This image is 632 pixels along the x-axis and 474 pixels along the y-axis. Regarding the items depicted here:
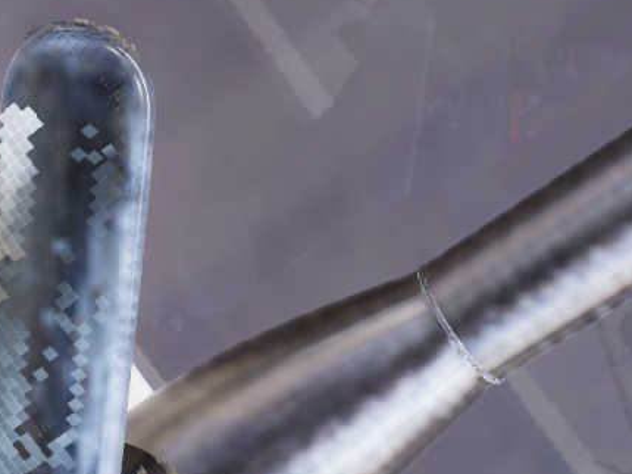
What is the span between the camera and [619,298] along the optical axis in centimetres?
23.2

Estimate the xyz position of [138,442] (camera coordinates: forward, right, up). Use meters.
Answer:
(0.247, -0.031, -0.036)

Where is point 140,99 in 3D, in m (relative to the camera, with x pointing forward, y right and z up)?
(0.174, -0.022, 0.017)

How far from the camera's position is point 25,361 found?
0.183 metres

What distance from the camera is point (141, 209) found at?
0.178 meters

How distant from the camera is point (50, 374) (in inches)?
7.18

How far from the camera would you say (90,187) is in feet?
0.580

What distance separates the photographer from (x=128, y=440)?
24.9 cm

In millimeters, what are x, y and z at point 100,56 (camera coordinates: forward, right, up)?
(173, -27, 22)

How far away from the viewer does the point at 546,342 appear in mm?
236

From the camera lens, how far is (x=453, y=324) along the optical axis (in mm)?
234

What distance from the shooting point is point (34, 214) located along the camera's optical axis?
17.9 centimetres
